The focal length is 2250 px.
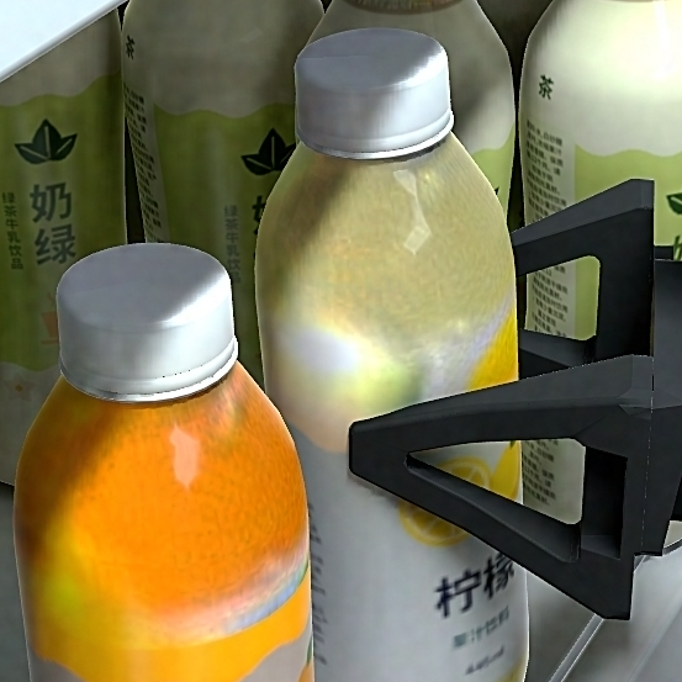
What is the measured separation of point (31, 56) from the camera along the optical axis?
32.0 centimetres

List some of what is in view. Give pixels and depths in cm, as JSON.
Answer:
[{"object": "orange juice bottle", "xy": [143, 574], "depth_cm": 48.6}]

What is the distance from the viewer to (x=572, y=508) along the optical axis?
0.72 metres

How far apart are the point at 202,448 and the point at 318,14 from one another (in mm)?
245

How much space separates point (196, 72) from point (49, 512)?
8.74 inches

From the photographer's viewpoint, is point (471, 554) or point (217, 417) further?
point (471, 554)

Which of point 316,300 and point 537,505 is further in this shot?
point 537,505

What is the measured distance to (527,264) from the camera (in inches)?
24.08

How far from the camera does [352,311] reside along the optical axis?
550 millimetres

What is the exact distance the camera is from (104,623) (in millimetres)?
494

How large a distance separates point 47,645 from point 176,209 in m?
0.23

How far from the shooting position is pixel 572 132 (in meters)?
0.66

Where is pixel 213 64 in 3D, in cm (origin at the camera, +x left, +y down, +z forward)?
(3.8, -8.3, 67.6)

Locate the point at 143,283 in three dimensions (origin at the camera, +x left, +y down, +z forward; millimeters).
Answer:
(42, -12, 486)

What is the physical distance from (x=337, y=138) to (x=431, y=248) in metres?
0.04

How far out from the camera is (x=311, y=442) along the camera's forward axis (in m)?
0.58

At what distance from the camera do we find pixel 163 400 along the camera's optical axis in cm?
48.0

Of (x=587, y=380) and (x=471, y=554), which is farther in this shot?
(x=471, y=554)
